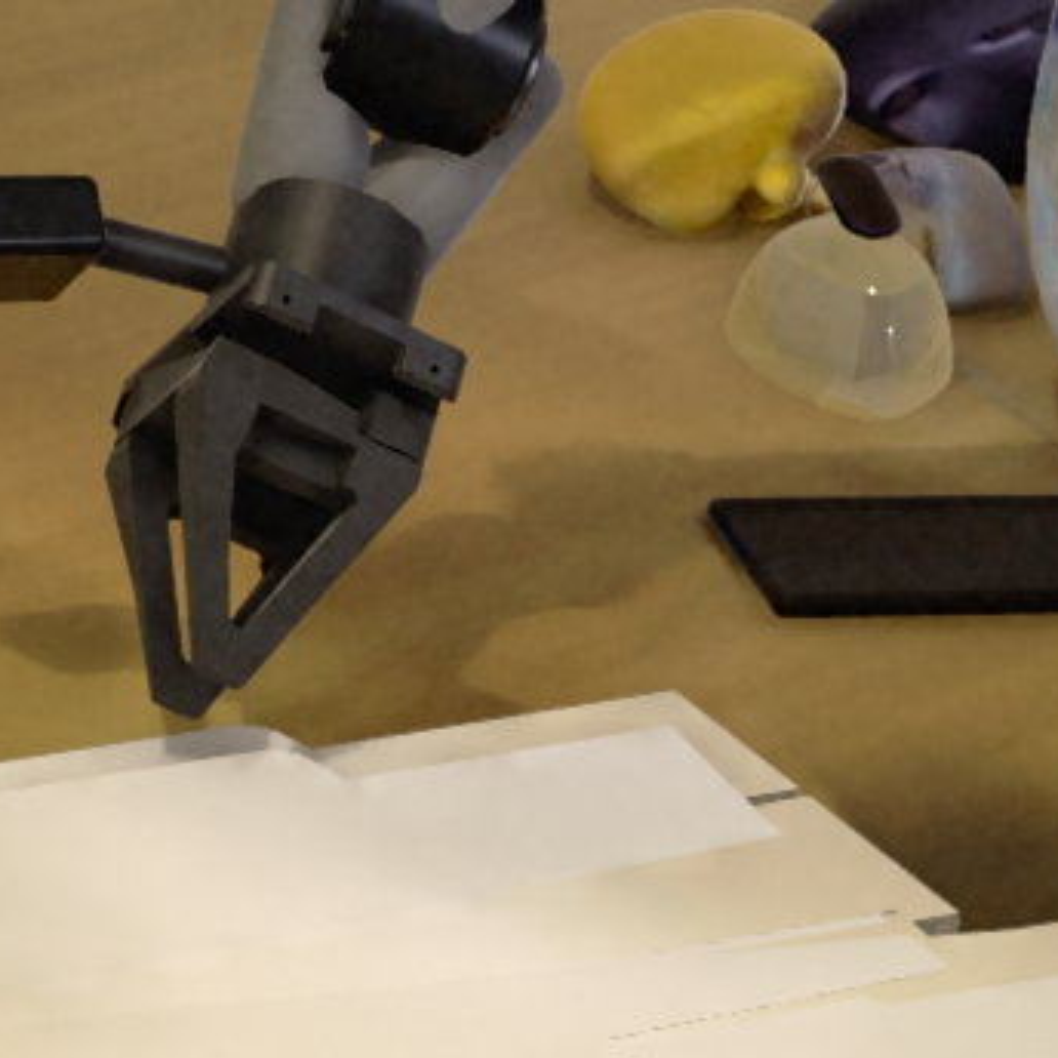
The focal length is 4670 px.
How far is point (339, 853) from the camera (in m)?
1.221
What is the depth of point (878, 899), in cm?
123.7
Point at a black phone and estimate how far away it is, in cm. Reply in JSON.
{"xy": [930, 570], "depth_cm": 144.9}
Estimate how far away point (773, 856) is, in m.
1.253
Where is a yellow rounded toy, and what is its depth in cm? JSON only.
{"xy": [690, 167], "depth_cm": 170.4}
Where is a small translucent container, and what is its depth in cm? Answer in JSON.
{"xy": [810, 315], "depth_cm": 157.7}
